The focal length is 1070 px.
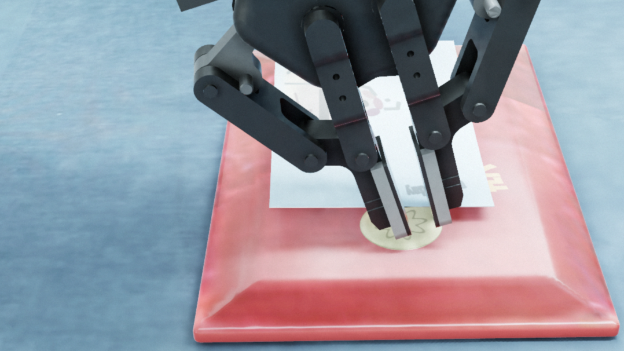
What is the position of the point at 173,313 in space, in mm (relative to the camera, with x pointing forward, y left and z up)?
(423, 55, -55)

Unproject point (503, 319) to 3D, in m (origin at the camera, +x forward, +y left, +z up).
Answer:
(0.402, -0.072, -0.054)

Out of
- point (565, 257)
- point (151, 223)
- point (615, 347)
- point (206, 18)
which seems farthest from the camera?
point (206, 18)

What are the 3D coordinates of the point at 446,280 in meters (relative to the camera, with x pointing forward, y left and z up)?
(0.416, -0.052, -0.041)

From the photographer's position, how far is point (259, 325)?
404 millimetres

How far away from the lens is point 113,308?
0.427 meters

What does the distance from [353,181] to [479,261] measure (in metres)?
0.066

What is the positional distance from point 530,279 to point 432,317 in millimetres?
43

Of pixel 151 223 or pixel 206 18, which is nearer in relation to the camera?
pixel 151 223

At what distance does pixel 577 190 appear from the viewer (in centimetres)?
48.2

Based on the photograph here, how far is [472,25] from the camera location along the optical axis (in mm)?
398

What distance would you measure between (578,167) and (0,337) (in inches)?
10.48

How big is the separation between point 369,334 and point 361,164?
0.064 meters

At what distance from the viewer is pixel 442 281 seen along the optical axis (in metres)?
0.416

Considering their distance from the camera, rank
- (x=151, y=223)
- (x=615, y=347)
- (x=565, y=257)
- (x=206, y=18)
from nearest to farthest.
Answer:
(x=615, y=347), (x=565, y=257), (x=151, y=223), (x=206, y=18)

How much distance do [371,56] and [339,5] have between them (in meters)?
0.023

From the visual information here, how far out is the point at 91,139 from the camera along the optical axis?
0.532m

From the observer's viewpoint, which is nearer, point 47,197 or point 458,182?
point 458,182

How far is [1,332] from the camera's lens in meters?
0.417

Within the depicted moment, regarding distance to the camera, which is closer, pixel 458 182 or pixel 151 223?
pixel 458 182

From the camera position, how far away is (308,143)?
1.297ft

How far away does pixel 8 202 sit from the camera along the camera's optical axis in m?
0.490

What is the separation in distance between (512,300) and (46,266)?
194mm
